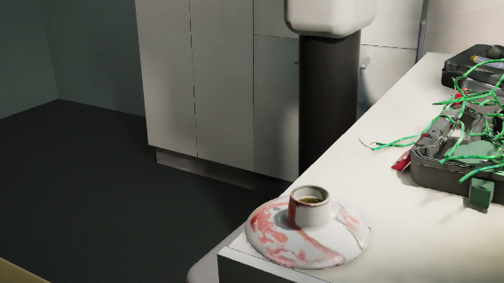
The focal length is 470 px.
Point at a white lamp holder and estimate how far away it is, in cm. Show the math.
Pixel: (308, 219)
Endpoints: (285, 266), (330, 196)
Apparent size = sqrt((330 - 285)^2 + (266 - 196)^2) = 83 px
Real size: about 8.6 cm
Distance from the camera = focal length * real size / apparent size = 470 * 8.6 / 83 = 48.7 cm
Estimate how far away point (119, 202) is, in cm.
201.7
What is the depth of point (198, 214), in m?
1.92
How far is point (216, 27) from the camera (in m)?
1.85
